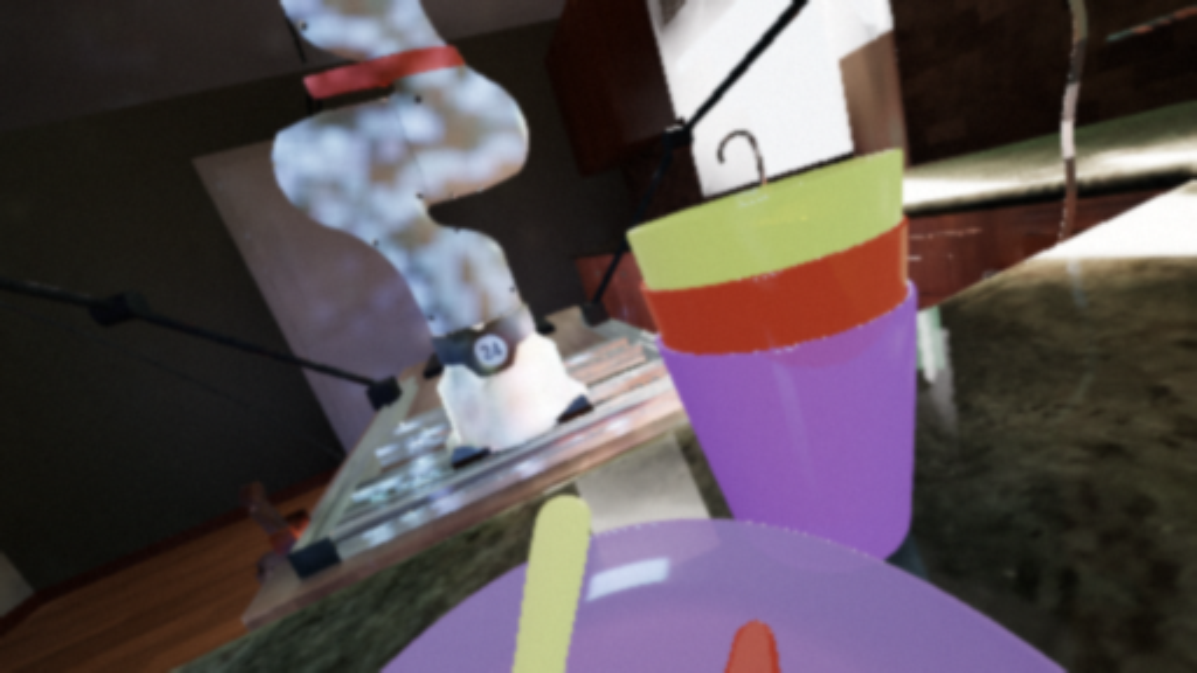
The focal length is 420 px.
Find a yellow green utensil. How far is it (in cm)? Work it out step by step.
Position in the image: (552, 601)
Opposite edges: (526, 581), (579, 590)
Apparent size = √((579 - 526)² + (590 - 581)²) = 54 px
Physical size ≈ 1.7 cm
Distance from the camera = focal length · physical size / apparent size = 420 · 1.7 / 54 = 13.2 cm
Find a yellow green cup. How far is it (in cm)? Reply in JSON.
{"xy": [667, 258], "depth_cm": 11.3}
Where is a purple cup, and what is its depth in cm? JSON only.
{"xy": [821, 424], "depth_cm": 10.9}
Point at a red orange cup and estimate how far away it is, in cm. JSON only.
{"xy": [833, 288], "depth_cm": 9.8}
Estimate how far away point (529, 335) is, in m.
0.495
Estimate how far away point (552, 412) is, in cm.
49.8
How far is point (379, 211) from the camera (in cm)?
41.3
